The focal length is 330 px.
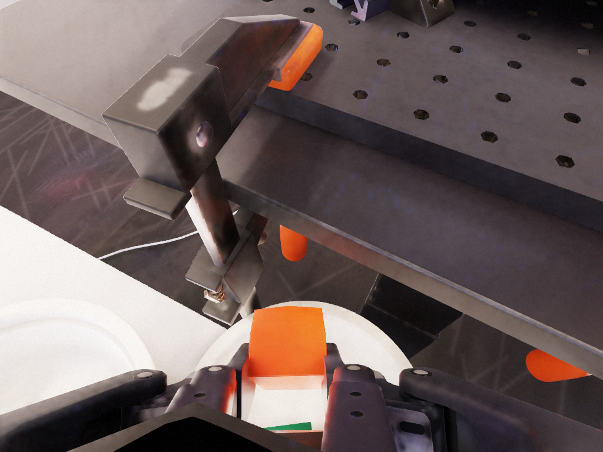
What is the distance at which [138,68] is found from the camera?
16.5 cm

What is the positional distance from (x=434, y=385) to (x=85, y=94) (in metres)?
0.185

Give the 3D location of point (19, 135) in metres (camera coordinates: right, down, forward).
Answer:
(-1.210, -0.387, 1.403)

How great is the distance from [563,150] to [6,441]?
0.169m

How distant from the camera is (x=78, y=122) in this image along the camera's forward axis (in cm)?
15.7

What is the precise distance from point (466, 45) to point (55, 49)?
0.209 metres

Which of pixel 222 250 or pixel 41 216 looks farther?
pixel 41 216

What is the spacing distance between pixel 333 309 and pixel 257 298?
54 mm

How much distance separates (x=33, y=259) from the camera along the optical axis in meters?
0.267

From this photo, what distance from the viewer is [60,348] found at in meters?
0.208

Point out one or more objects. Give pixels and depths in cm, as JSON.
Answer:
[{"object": "red block", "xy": [283, 330], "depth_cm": 12.5}]

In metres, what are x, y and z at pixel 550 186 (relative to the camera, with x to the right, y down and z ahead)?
(0.082, -0.013, 0.108)

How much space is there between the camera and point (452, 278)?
0.339 ft

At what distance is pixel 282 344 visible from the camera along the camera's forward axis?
0.402 feet

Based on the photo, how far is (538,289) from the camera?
10.1 centimetres

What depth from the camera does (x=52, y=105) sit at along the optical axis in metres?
0.157

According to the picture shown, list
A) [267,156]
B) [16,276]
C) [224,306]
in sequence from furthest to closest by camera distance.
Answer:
1. [16,276]
2. [224,306]
3. [267,156]

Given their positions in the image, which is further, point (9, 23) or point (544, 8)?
point (9, 23)
